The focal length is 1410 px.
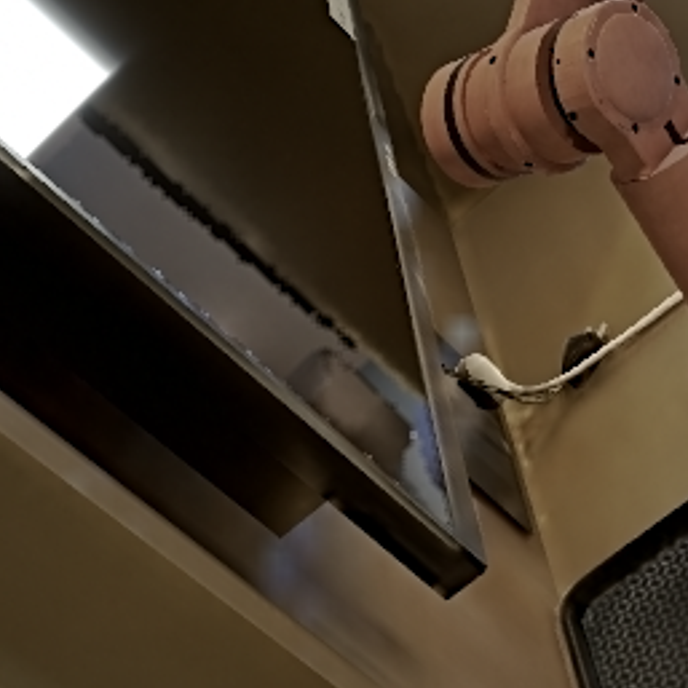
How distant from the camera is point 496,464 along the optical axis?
1.114 metres

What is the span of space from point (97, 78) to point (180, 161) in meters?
0.051

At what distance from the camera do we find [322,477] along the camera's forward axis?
0.586 meters

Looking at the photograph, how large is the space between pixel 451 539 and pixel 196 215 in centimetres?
18.0

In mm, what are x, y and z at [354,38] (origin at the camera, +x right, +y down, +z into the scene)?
(10, -265, 1244)

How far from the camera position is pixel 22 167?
514 mm

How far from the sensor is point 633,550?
0.991m

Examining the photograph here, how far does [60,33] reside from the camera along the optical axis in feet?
2.111

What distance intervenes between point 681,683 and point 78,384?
0.445 metres

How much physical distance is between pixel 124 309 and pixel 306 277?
161 mm

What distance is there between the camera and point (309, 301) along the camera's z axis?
668 mm

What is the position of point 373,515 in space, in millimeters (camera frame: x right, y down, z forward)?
(13, 73, 597)

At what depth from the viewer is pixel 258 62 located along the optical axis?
90.5 cm

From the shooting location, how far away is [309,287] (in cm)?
68.2

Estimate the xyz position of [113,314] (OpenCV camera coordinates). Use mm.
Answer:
(-88, -11, 545)

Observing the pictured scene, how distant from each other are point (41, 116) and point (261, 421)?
0.147m

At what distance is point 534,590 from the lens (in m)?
1.014
